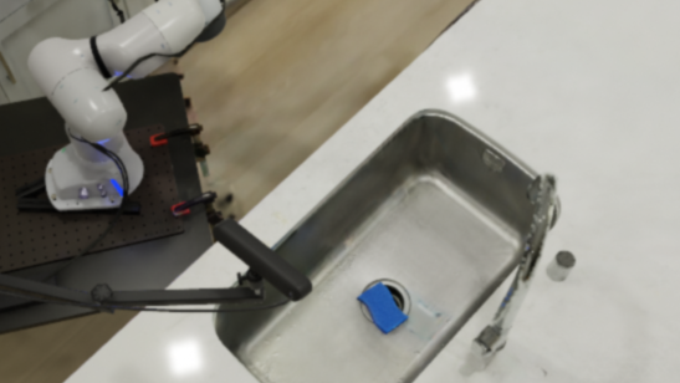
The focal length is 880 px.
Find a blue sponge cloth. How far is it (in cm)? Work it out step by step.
Position in the image: (382, 296)
Edges: (368, 289), (396, 326)
Apparent size = √((396 - 368)² + (326 - 289)²) = 46 px
Actual size ≈ 11.2 cm
Depth = focal length × actual size / apparent size = 880 × 11.2 / 46 = 214.3 cm
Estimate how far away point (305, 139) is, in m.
3.090
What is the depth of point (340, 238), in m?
2.108
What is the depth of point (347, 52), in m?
3.272
